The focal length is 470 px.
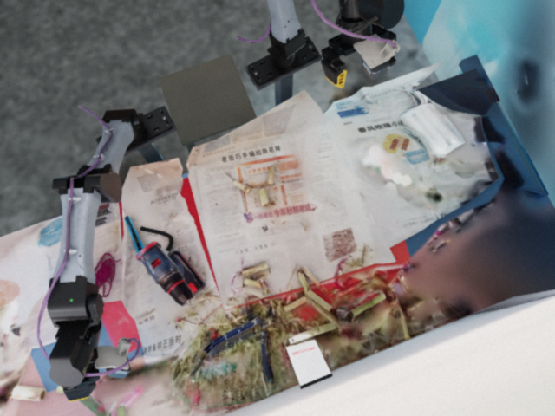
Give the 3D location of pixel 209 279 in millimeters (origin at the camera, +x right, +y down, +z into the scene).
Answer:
(-173, 182, 1197)

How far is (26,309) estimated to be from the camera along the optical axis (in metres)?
1.184

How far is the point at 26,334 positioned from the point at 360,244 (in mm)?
865

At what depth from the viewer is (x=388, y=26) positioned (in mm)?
832

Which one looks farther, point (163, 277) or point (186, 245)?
point (186, 245)

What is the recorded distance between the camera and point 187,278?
114.8cm

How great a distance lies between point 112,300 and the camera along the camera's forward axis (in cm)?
118.6

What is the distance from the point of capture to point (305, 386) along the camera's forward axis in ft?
3.326

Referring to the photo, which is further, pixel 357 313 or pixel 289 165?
pixel 289 165

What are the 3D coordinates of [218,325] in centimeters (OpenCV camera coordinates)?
(-14.5, 29.0, 116.5)

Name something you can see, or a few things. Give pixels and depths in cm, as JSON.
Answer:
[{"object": "newspaper sheets", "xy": [311, 212], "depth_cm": 123.8}]

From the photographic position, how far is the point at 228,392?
1.119m

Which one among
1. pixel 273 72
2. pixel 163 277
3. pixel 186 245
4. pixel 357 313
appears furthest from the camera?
pixel 273 72

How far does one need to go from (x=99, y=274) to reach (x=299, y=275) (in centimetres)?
50.6

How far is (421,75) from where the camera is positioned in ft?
4.451

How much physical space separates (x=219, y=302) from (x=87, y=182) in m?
0.460

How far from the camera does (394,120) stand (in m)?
1.305

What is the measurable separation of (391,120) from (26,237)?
3.366ft
